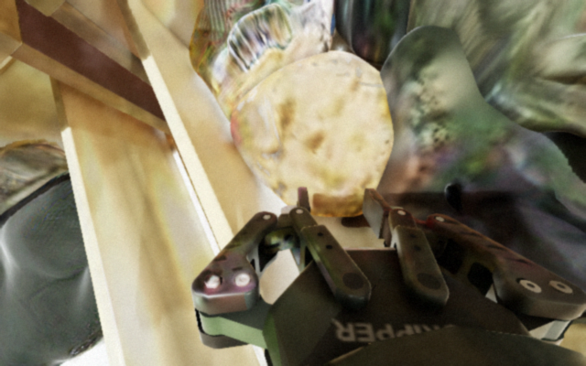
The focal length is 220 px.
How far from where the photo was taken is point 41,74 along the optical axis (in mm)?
300

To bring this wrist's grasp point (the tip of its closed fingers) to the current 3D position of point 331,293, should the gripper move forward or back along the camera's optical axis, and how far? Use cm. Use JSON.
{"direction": "back", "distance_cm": 9.7}

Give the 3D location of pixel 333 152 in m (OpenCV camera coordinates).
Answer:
(0.041, -0.031, 0.215)

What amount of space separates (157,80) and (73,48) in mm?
154

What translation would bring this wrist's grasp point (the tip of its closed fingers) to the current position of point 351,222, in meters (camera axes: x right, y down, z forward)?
(0.032, 0.032, 0.067)

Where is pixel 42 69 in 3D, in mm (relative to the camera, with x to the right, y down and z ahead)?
(-243, -111, 209)

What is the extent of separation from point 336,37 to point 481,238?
1.055 ft

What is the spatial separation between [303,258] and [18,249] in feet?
1.27

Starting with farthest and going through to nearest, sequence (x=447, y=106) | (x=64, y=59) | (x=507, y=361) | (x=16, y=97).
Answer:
(x=16, y=97)
(x=64, y=59)
(x=447, y=106)
(x=507, y=361)

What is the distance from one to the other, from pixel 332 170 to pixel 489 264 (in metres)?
0.14

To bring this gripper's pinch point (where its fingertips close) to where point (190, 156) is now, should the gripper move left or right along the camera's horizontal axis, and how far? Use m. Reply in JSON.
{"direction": "left", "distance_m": 0.109}

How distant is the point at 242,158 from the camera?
25.6 centimetres

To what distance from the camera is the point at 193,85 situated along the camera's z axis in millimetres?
257

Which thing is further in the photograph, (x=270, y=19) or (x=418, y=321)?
(x=270, y=19)

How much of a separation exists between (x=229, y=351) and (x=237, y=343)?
0.622ft

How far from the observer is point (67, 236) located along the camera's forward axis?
26.2 centimetres

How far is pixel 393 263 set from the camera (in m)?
0.09

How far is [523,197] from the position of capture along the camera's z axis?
0.485 feet

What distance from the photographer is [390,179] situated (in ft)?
0.67

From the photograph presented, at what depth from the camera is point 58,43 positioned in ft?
0.74

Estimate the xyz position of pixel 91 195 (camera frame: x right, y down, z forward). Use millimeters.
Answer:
(-182, 11, 194)

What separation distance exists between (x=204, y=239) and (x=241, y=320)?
0.25 m

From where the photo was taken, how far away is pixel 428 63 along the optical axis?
0.17m

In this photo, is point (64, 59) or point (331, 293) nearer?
point (331, 293)

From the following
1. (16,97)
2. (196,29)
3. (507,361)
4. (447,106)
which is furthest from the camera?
(16,97)

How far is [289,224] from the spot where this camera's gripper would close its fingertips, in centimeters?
6.3

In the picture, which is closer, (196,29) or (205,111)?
(205,111)
